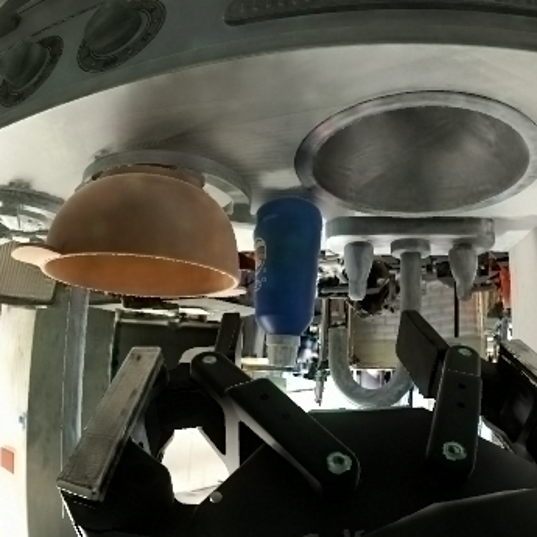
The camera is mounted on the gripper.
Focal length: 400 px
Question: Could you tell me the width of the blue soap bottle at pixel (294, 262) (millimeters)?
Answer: 47

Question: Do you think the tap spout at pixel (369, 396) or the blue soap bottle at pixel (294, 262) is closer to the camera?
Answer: blue soap bottle

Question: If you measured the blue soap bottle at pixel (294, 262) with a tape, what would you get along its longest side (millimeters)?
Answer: 101

